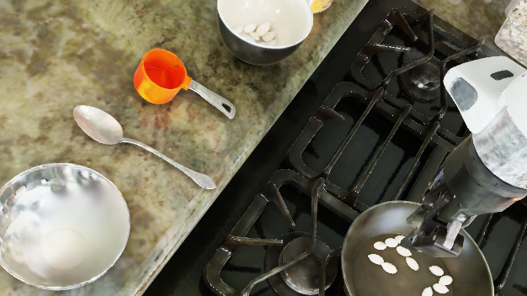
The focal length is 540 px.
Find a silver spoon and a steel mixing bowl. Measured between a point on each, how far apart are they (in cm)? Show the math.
Silver spoon: at (108, 134), depth ~ 59.4 cm
Steel mixing bowl: at (47, 203), depth ~ 52.9 cm
Offset in the image plane ~ 9.2 cm
Depth offset = 59.4 - 52.9 = 6.5 cm
Distance = sqrt(offset in the image plane**2 + depth offset**2) = sqrt(9.2**2 + 6.5**2) = 11.3 cm
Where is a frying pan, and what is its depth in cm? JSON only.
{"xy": [366, 229], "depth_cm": 71.6}
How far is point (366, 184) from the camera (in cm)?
83.4
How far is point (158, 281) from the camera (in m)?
0.71
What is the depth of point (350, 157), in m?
0.85
